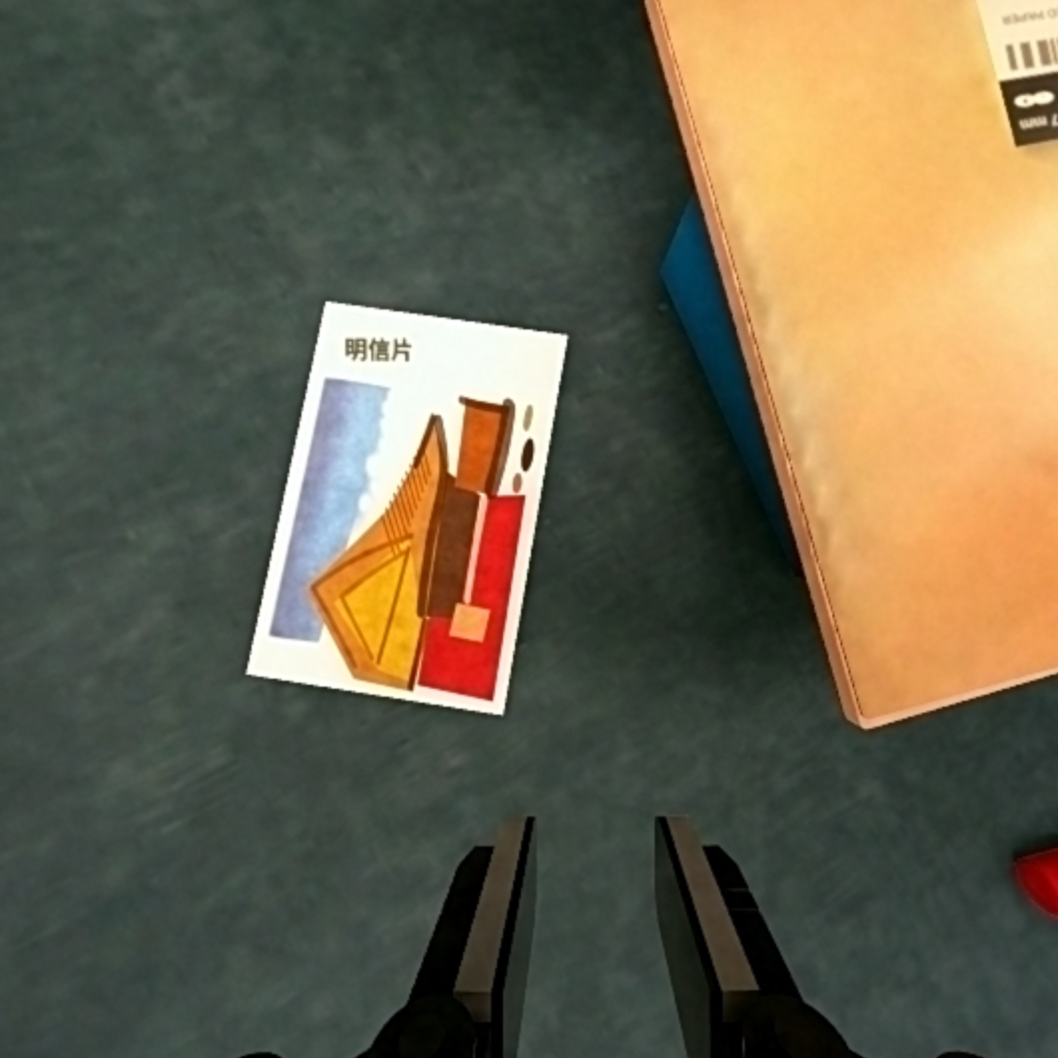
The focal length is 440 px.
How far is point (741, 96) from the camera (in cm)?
12.2
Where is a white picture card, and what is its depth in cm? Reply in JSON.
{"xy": [378, 599], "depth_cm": 16.6}
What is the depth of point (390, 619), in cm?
16.6
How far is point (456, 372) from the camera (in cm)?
17.2
